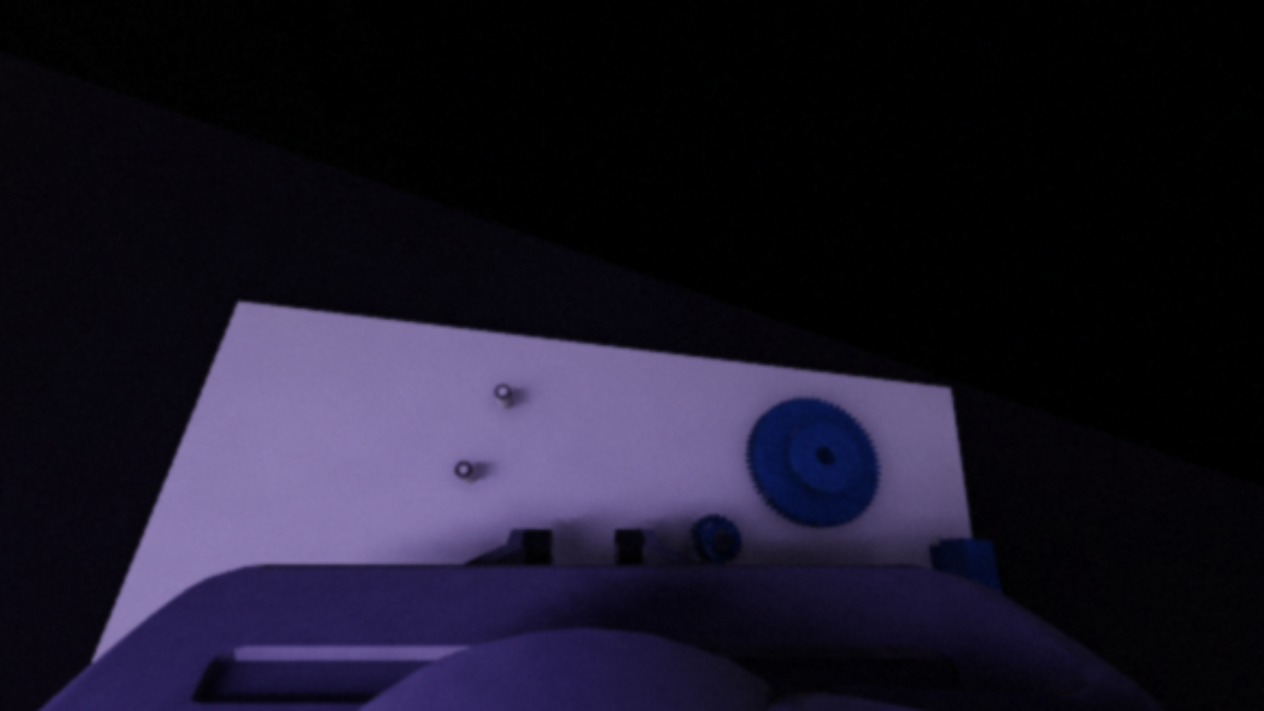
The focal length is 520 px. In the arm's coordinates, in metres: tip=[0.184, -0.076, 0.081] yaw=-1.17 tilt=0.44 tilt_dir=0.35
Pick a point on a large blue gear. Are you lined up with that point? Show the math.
Large blue gear: at (803, 484)
Spot straight below the gripper: (580, 549)
Gap right in the picture ~ 0.102 m
Gap up in the picture ~ 0.027 m
Picture right, in the arm's axes = (cos(yaw), sin(yaw)) = (cos(-1.17), sin(-1.17)) = (0.390, -0.921)
Picture up, in the arm's axes = (-sin(yaw), cos(yaw)) = (0.921, 0.390)
Move = gap right * picture right + gap up * picture up = 0.102 * (0.390, -0.921) + 0.027 * (0.921, 0.390) = (0.065, -0.083) m
New position = tip + move = (0.184, -0.076) + (0.065, -0.083) = (0.249, -0.159) m
Distance to move = sqrt(0.065**2 + (-0.083)**2) = 0.105 m
Lined up (within 0.02 m)? 0.105 >= 0.02, so no
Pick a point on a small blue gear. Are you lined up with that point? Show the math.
Small blue gear: at (731, 543)
Spot straight below the gripper: (580, 549)
Gap right in the picture ~ 0.065 m
Gap up in the picture ~ 0.002 m
Picture right, in the arm's axes = (cos(yaw), sin(yaw)) = (cos(-1.17), sin(-1.17)) = (0.390, -0.921)
Picture up, in the arm's axes = (-sin(yaw), cos(yaw)) = (0.921, 0.390)
Move = gap right * picture right + gap up * picture up = 0.065 * (0.390, -0.921) + 0.002 * (0.921, 0.390) = (0.027, -0.059) m
New position = tip + move = (0.184, -0.076) + (0.027, -0.059) = (0.211, -0.135) m
Distance to move = sqrt(0.027**2 + (-0.059)**2) = 0.065 m
Lined up (within 0.02 m)? 0.065 >= 0.02, so no
